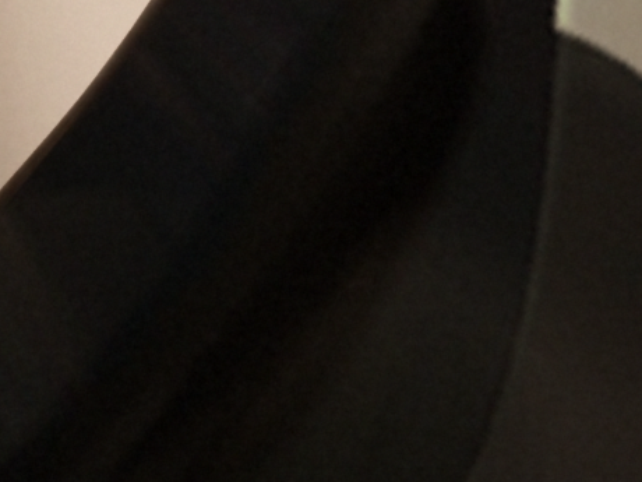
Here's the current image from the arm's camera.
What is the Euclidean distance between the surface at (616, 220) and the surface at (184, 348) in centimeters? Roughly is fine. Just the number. 3
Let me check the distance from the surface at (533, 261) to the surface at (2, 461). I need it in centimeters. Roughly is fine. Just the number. 4
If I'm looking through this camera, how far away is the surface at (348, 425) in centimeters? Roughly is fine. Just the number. 8
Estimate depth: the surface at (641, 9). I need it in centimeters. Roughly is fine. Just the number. 8
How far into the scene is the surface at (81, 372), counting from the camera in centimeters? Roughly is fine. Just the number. 8
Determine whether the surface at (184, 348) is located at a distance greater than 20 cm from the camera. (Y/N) N
